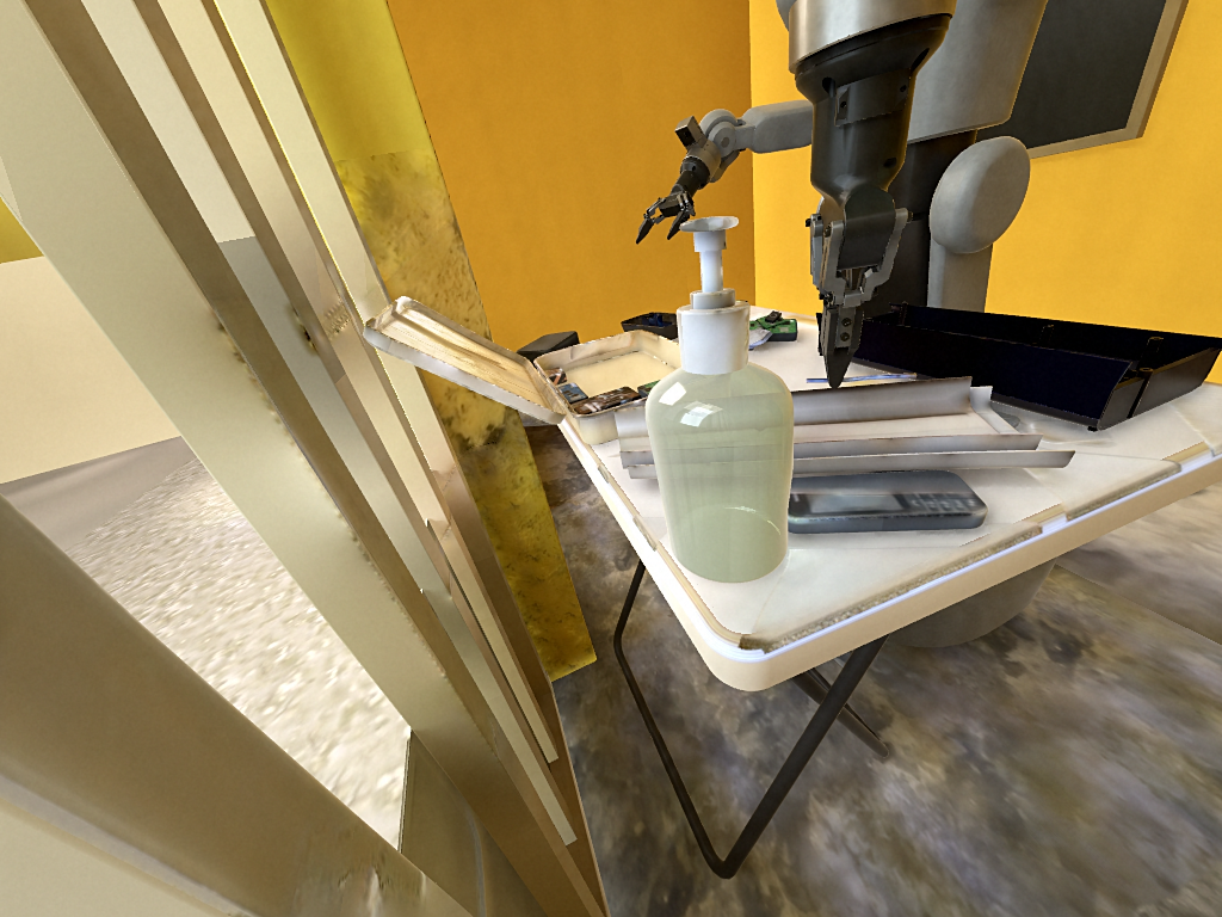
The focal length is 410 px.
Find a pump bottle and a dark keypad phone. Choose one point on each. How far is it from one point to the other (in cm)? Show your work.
Pump bottle: at (717, 487), depth: about 20.6 cm
Dark keypad phone: at (826, 503), depth: about 27.8 cm
Offset in the image plane: about 9.4 cm
Depth offset = 27.8 - 20.6 = 7.2 cm
Straight-line distance = sqrt(offset in the image plane^2 + depth offset^2) = sqrt(9.4^2 + 7.2^2) = 11.8 cm
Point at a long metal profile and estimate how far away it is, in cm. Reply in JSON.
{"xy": [870, 426], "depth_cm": 33.4}
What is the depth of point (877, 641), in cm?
49.0
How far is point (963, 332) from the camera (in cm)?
48.2
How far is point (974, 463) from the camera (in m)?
0.269
